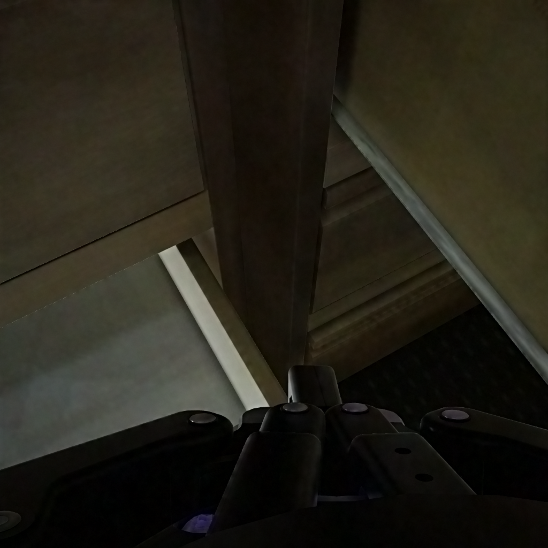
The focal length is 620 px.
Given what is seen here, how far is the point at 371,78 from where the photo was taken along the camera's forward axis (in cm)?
33.4

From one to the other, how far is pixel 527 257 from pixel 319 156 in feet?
0.52

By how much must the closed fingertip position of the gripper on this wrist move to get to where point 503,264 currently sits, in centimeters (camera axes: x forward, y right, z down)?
(13.2, 10.1, -4.0)

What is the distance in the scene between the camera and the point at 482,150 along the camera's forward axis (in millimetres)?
276

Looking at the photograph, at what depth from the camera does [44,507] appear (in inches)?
3.31

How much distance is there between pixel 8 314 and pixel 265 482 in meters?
0.34

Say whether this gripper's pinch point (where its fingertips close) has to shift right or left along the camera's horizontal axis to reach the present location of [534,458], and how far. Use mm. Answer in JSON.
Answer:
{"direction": "right", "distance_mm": 32}

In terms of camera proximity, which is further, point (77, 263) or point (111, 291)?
point (111, 291)

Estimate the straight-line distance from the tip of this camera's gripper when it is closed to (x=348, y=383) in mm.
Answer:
724

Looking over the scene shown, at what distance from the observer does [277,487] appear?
80mm

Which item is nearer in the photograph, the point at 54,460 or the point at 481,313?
the point at 54,460

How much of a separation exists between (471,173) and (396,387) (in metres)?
0.62

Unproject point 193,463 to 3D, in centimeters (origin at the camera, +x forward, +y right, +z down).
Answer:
(11.1, -1.4, 3.4)

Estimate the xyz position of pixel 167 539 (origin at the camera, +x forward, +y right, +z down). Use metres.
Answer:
(0.080, -0.014, 0.034)

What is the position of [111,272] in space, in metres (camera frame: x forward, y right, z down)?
(0.402, -0.105, -0.001)

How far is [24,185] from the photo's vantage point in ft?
0.99

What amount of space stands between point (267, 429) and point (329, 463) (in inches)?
0.70

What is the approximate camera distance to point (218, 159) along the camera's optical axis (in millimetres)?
366

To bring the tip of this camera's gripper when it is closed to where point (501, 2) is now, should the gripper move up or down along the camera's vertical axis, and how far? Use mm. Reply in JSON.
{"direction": "up", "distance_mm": 134}

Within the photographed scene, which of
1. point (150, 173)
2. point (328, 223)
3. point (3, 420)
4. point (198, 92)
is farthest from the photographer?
point (3, 420)

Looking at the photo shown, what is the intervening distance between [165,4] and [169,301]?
36.3cm

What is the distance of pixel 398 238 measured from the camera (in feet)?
1.88

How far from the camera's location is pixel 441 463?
0.09 metres

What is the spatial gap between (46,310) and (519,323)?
0.44 m

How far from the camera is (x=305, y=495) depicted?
0.08 metres

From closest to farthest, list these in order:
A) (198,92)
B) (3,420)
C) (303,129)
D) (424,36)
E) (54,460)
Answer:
(54,460)
(424,36)
(198,92)
(303,129)
(3,420)

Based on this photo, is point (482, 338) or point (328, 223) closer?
point (328, 223)
